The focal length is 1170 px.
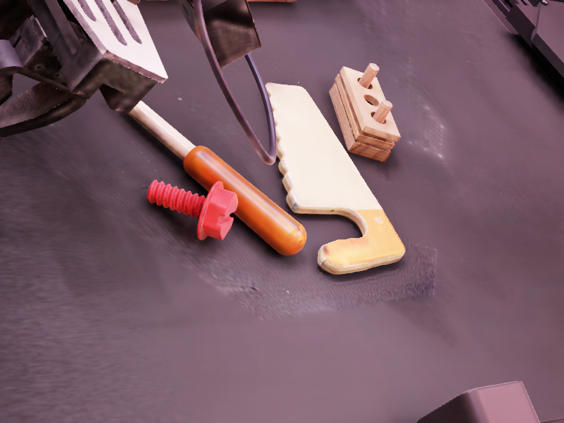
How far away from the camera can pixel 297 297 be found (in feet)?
2.173

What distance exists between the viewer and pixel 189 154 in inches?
27.10

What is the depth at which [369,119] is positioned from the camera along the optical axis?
79.6cm

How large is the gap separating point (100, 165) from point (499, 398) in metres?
0.257

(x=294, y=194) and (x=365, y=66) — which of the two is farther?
(x=365, y=66)

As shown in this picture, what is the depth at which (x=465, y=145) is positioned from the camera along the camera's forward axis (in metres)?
0.889

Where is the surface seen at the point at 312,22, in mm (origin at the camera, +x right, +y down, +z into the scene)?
(24, -149, 920)

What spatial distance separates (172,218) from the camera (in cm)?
66.2

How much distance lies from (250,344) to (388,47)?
0.405m

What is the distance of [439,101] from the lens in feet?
3.025

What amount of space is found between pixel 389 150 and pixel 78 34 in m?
0.324

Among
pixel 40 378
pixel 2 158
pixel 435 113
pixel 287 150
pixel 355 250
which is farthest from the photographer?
pixel 435 113

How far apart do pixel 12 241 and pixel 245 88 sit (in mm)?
259

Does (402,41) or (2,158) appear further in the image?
(402,41)

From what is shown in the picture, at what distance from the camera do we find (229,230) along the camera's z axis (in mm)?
678

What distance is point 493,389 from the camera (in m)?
0.598

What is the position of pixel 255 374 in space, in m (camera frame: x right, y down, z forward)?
(-0.014, 0.084, 0.601)
